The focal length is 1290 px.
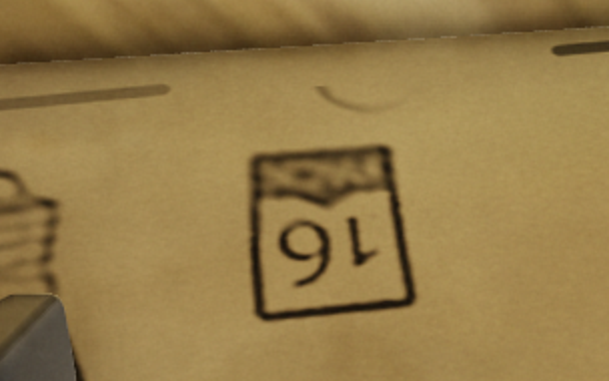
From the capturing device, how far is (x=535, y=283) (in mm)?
144

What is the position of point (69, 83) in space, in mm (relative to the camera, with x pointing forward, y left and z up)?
(165, 29, 13)

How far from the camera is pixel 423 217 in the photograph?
0.492 ft

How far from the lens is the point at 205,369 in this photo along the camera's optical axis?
13.9cm

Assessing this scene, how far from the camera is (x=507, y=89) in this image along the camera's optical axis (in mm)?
161

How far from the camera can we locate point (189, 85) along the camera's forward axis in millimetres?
164

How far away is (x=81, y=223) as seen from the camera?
0.152 m

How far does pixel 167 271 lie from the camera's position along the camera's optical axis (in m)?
0.147

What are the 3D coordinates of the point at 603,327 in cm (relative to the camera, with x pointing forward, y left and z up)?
(14.0, -3.3, -1.5)

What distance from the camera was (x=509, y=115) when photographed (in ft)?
0.520

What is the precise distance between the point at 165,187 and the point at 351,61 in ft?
0.097

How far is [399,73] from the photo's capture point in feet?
0.537

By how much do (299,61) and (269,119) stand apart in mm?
10

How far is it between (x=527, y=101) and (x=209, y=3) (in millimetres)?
42

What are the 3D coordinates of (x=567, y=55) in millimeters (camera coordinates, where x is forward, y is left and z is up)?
(164, -34, 17)
